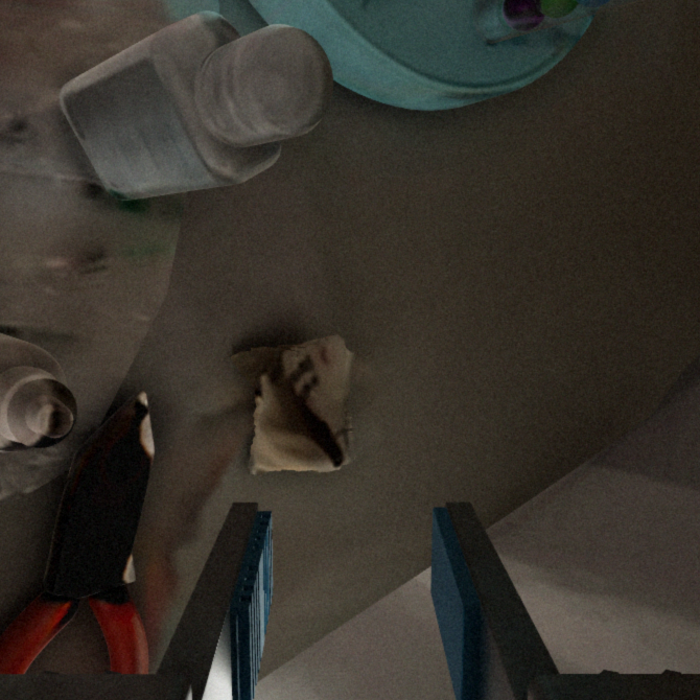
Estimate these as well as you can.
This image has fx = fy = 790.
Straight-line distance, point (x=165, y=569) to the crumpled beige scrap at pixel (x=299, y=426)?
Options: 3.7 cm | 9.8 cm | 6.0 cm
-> 6.0 cm
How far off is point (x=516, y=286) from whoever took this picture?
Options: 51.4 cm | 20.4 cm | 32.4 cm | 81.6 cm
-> 32.4 cm
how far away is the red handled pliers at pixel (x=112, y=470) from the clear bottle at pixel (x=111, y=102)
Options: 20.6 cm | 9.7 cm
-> 9.7 cm
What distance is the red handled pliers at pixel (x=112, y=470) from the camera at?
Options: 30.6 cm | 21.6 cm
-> 21.6 cm
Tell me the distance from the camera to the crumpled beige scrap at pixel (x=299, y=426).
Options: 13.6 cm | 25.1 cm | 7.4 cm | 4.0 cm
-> 25.1 cm
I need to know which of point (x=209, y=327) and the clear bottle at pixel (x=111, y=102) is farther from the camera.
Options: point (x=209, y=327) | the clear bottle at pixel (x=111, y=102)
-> point (x=209, y=327)
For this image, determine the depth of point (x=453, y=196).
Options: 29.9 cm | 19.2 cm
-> 29.9 cm
